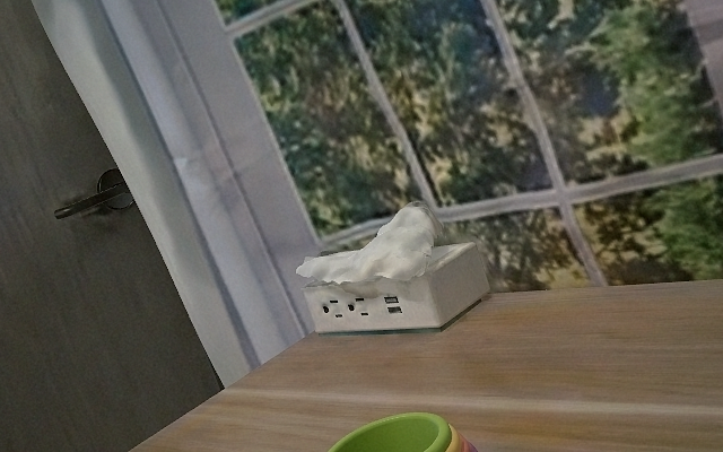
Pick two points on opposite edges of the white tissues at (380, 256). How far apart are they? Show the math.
Physical size ≈ 9.7 cm
Edges: (333, 281), (442, 224)
Size in the image = √((442 - 333)² + (281 - 224)²) = 123 px
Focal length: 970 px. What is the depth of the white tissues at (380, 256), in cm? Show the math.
Depth = focal length · physical size / size in the image = 970 · 9.7 / 123 = 76.5 cm
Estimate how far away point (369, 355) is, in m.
0.726
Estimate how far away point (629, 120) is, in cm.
63.2
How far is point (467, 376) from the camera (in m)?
0.623
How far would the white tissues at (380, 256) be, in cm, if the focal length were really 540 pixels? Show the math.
Depth = focal length · physical size / size in the image = 540 · 9.7 / 123 = 42.6 cm
